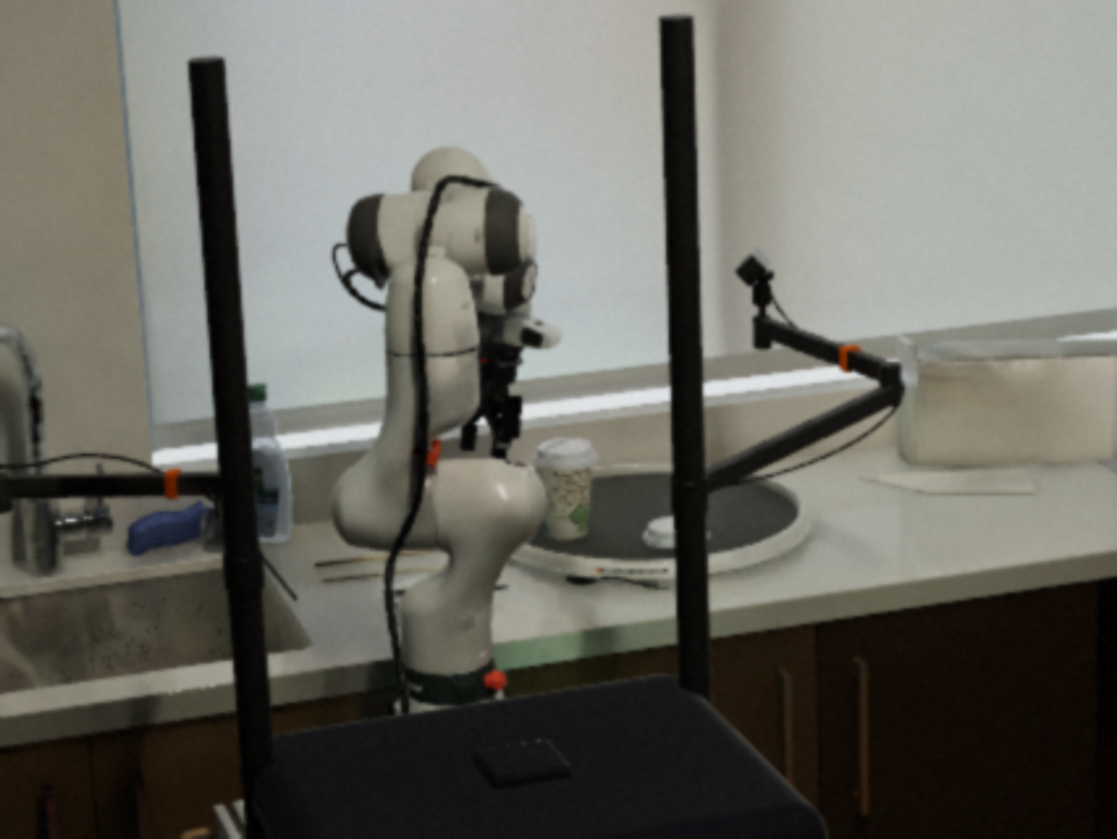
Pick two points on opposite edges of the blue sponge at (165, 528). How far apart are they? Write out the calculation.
True size ≈ 11.6 cm
Edge pixels: (129, 538), (204, 518)
Apparent size = √((204 − 129)² + (538 − 518)²) = 78 px
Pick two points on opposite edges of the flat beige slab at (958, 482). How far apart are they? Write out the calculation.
True size ≈ 24.1 cm
Edge pixels: (868, 482), (1030, 482)
Apparent size = 1030 − 868 = 162 px
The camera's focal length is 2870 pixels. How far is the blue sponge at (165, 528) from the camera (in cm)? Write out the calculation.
Depth = focal length × true size / apparent size = 2870 × 11.6 / 78 = 426.8 cm
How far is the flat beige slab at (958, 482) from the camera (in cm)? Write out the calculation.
Depth = focal length × true size / apparent size = 2870 × 24.1 / 162 = 427.0 cm
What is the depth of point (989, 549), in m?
3.989
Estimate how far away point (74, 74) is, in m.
3.935
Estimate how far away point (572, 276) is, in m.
4.331
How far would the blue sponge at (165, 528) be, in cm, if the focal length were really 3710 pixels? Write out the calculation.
Depth = focal length × true size / apparent size = 3710 × 11.6 / 78 = 551.7 cm
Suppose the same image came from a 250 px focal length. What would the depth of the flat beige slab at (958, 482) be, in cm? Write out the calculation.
Depth = focal length × true size / apparent size = 250 × 24.1 / 162 = 37.2 cm
